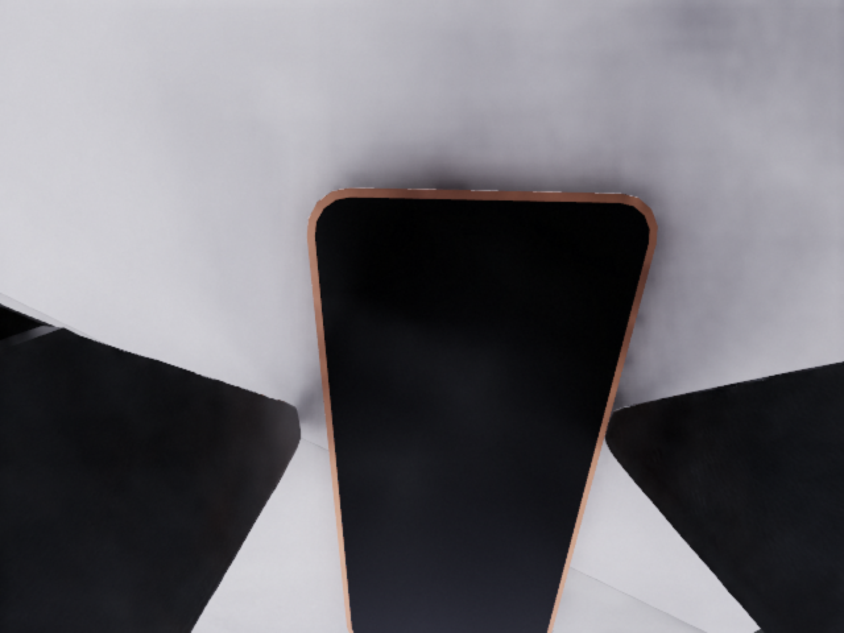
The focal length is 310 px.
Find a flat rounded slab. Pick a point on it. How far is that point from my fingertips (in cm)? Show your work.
Where the fingertips would meet: pixel (456, 400), depth ≈ 8.4 cm
Flat rounded slab: pixel (464, 334), depth ≈ 7.4 cm
Ahead = object depth − fingertip depth = 7.4 − 8.4 = -1.0 cm
Right of the fingertips ≈ 0.1 cm
Down from the fingertips ≈ -1.8 cm
Total distance = √(ahead² + right² + down²) = √((-1.0)² + 0.1² + (-1.8)²) = 2.1 cm
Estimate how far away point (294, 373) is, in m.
0.088
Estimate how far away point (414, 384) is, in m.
0.078
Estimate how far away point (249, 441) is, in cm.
6.2
